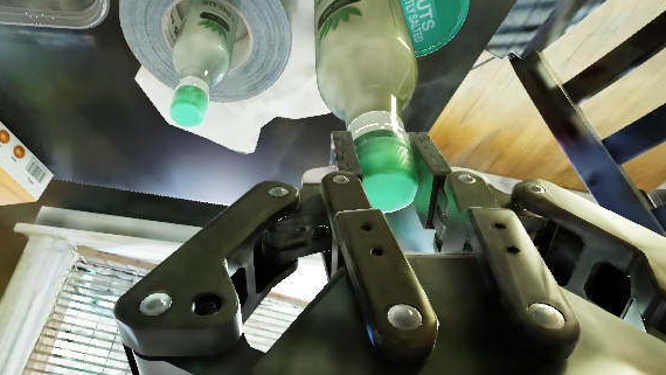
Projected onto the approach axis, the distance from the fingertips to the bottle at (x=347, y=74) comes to 2.5 centimetres.
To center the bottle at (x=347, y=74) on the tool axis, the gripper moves 1.0 centimetres to the left and 2.5 centimetres up.
